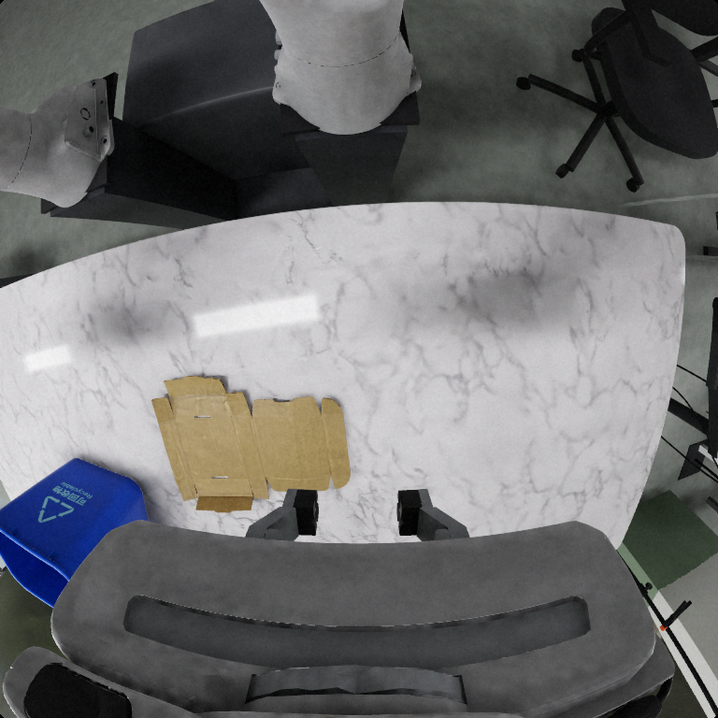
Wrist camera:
The distance from the camera to the brown flattened cardboard seen at (204, 443) is 48 centimeters.
The spot at pixel (243, 226) sits 40 centimeters from the camera.
In the real scene, the brown flattened cardboard seen at (204, 443) and the spot at pixel (211, 139) are separated by 59 centimeters, point to point.
Checking the spot at pixel (500, 581) against the spot at pixel (337, 320), the one with less depth is the spot at pixel (500, 581).
